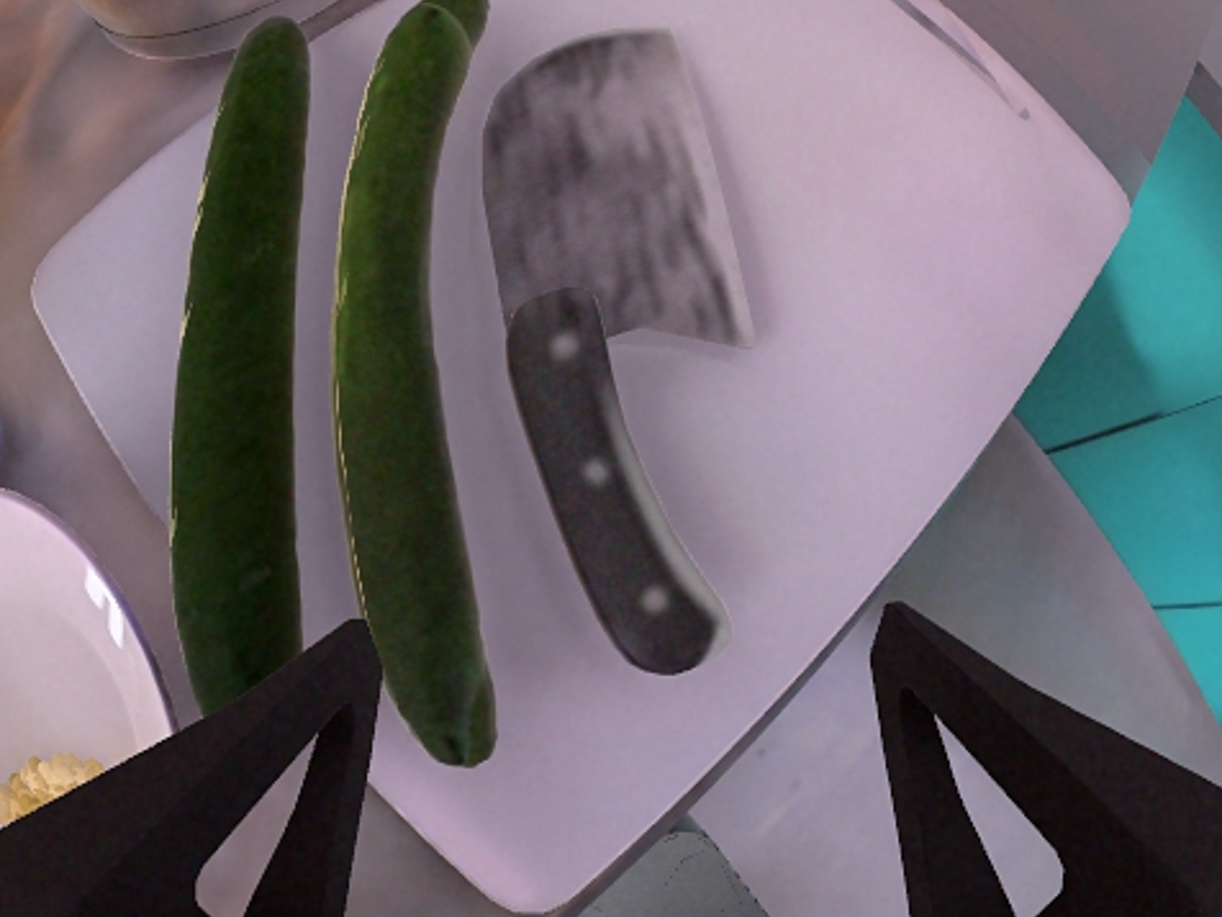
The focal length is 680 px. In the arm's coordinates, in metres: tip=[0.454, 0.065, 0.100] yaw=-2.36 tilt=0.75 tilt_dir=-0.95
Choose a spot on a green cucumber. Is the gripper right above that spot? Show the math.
Green cucumber: pixel (245, 427)
Spot straight below the gripper: (577, 627)
Error right in the image ≈ -0.098 m
Error up in the image ≈ 0.054 m
Image right, in the arm's axes = (cos(yaw), sin(yaw)) = (cos(-2.36), sin(-2.36)) = (-0.710, -0.704)
Image up, in the arm's axes = (-sin(yaw), cos(yaw)) = (0.704, -0.710)
Move = error right × image right + error up × image up = -0.098 × (-0.710, -0.704) + 0.054 × (0.704, -0.710) = (0.108, 0.031) m
New position = tip + move = (0.454, 0.065) + (0.108, 0.031) = (0.562, 0.096) m
Distance to move = √(0.108² + 0.031²) = 0.112 m
Lined up (within 0.02 m)? 0.112 ≥ 0.02, so no
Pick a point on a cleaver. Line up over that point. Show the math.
Cleaver: pixel (619, 111)
Spot straight below the gripper: (577, 627)
Error right in the image ≈ 0.013 m
Error up in the image ≈ 0.190 m
Image right, in the arm's axes = (cos(yaw), sin(yaw)) = (cos(-2.36), sin(-2.36)) = (-0.710, -0.704)
Image up, in the arm's axes = (-sin(yaw), cos(yaw)) = (0.704, -0.710)
Move = error right × image right + error up × image up = 0.013 × (-0.710, -0.704) + 0.190 × (0.704, -0.710) = (0.125, -0.144) m
New position = tip + move = (0.454, 0.065) + (0.125, -0.144) = (0.579, -0.079) m
Distance to move = √(0.125² + (-0.144)²) = 0.191 m
Lined up already (within 0.02 m)? 0.191 ≥ 0.02, so no
